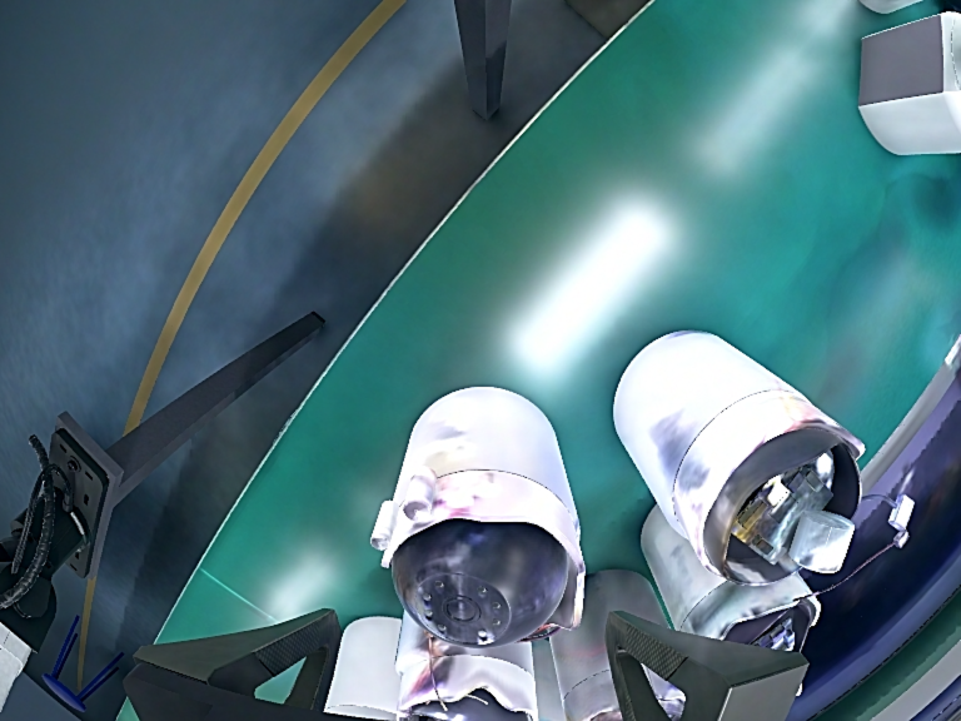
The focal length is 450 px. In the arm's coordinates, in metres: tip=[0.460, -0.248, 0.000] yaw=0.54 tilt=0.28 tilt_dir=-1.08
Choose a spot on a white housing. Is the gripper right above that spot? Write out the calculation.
White housing: pixel (730, 409)
Going straight down, the gripper lands at: (473, 604)
Error right in the image: about 0.105 m
Error up in the image: about 0.059 m
Image right, in the arm's axes = (cos(yaw), sin(yaw)) = (cos(0.54), sin(0.54)) = (0.858, 0.514)
Image up, in the arm's axes = (-sin(yaw), cos(yaw)) = (-0.514, 0.858)
Move = error right * image right + error up * image up = 0.105 * (0.858, 0.514) + 0.059 * (-0.514, 0.858) = (0.060, 0.105) m
Goal = tip + move = (0.460, -0.248) + (0.060, 0.105) = (0.520, -0.143) m
Length of the move = sqrt(0.060^2 + 0.105^2) = 0.121 m
Lined up (within 0.02 m)? 0.121 >= 0.02, so no
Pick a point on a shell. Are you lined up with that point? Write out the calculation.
Shell: pixel (820, 466)
Going straight down, the gripper lands at: (473, 604)
Error right in the image: about 0.148 m
Error up in the image: about 0.039 m
Image right, in the arm's axes = (cos(yaw), sin(yaw)) = (cos(0.54), sin(0.54)) = (0.858, 0.514)
Image up, in the arm's axes = (-sin(yaw), cos(yaw)) = (-0.514, 0.858)
Move = error right * image right + error up * image up = 0.148 * (0.858, 0.514) + 0.039 * (-0.514, 0.858) = (0.107, 0.110) m
Goal = tip + move = (0.460, -0.248) + (0.107, 0.110) = (0.567, -0.138) m
Length of the move = sqrt(0.107^2 + 0.110^2) = 0.153 m
Lined up (within 0.02 m)? 0.153 >= 0.02, so no
